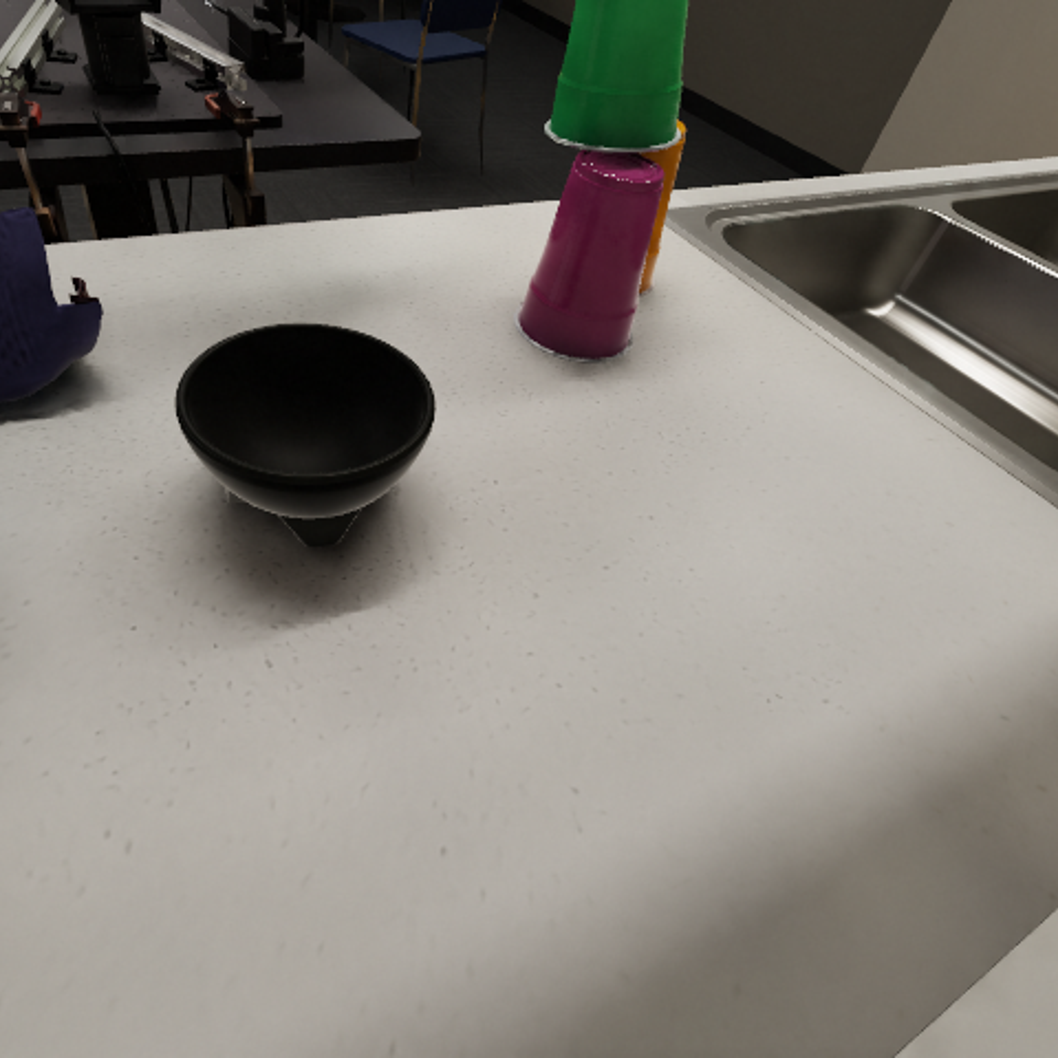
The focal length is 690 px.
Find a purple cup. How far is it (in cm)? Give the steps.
Pixel: (578, 289)
Edges: (544, 246), (643, 265)
Apparent size = sqrt((643 - 544)^2 + (265 - 246)^2) = 101 px
True size ≈ 6.7 cm
Depth = focal length * true size / apparent size = 690 * 6.7 / 101 = 45.8 cm
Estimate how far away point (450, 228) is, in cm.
61.8
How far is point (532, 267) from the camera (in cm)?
58.7
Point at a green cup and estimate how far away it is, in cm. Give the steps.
Pixel: (605, 58)
Edges: (562, 72), (681, 78)
Apparent size = sqrt((681 - 562)^2 + (78 - 72)^2) = 119 px
True size ≈ 7.4 cm
Depth = focal length * true size / apparent size = 690 * 7.4 / 119 = 42.9 cm
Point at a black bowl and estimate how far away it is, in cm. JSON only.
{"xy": [360, 411], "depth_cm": 38.6}
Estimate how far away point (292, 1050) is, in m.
0.214
